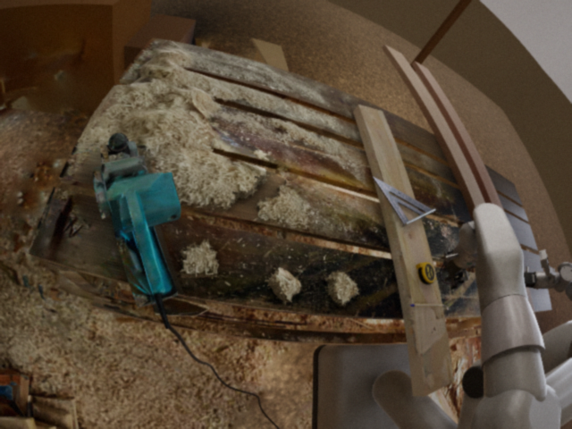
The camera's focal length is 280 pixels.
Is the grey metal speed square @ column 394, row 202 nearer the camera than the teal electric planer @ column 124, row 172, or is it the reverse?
The teal electric planer

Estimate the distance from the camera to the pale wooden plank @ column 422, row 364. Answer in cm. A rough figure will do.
~58 cm

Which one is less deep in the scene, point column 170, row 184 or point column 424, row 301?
Point column 170, row 184

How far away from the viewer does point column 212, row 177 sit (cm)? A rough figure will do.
~66 cm

